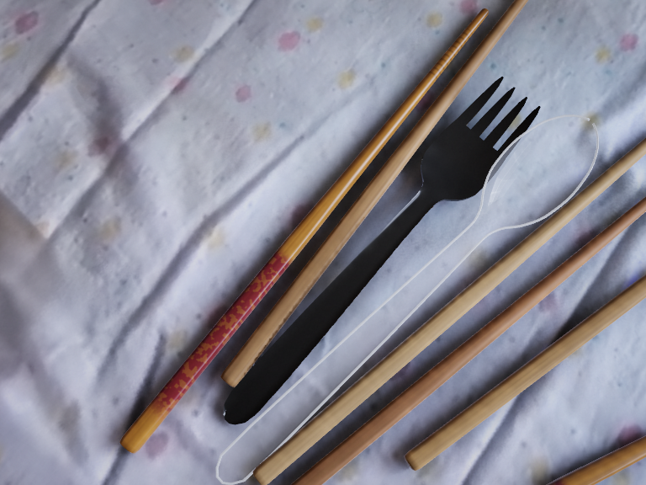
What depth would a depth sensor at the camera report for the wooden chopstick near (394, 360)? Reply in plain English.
Roughly 263 millimetres.
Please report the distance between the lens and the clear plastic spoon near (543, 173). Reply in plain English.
Its depth is about 290 millimetres.
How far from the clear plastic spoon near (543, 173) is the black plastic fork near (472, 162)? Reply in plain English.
Just about 30 millimetres.
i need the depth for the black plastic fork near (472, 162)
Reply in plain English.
Maybe 291 millimetres.
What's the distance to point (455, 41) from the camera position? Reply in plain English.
Around 303 millimetres.
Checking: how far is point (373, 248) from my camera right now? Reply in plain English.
That's 271 millimetres.
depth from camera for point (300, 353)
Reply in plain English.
Estimated at 263 millimetres.
